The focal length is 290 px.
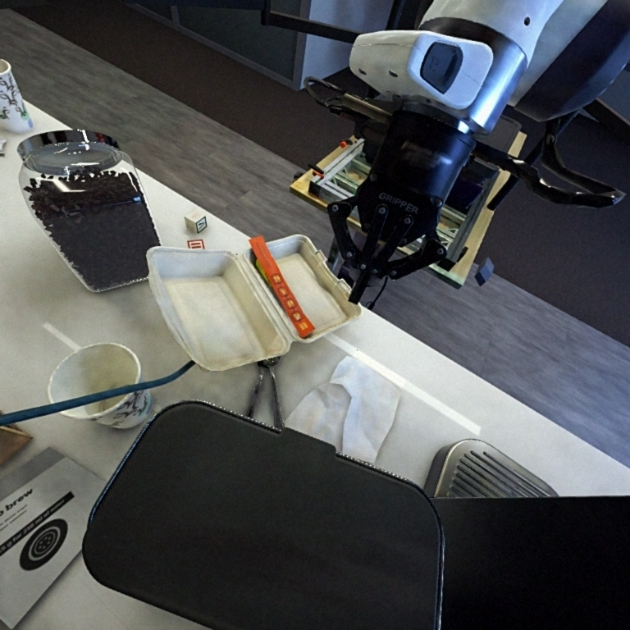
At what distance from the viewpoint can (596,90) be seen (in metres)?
0.261

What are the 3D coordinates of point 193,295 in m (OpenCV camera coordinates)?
(-0.203, -0.032, 0.488)

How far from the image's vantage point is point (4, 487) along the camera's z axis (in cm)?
34.4

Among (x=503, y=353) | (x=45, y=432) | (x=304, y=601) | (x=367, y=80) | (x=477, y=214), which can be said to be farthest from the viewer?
(x=503, y=353)

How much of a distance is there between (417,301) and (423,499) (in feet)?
5.516

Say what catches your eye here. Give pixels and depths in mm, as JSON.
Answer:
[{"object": "black box", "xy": [184, 541], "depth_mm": 190}, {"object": "blue cable", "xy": [38, 413], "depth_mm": 235}, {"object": "takeout container", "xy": [244, 329], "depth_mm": 489}, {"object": "coffee jar", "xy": [78, 195], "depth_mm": 375}]

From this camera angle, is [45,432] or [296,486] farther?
[45,432]

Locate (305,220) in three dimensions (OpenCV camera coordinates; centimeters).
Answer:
(-6.4, -64.6, 199.9)

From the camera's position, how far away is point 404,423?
486 mm

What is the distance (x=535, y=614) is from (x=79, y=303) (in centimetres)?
65.5

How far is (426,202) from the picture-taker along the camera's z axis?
0.269 metres

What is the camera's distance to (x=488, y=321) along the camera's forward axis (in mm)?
1828

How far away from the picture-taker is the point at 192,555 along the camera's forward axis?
187mm

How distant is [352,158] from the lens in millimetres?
1017

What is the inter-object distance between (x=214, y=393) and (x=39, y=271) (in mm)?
377

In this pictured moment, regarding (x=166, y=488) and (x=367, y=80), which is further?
(x=367, y=80)

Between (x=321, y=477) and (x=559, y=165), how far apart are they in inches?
15.93

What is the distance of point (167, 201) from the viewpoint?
650 mm
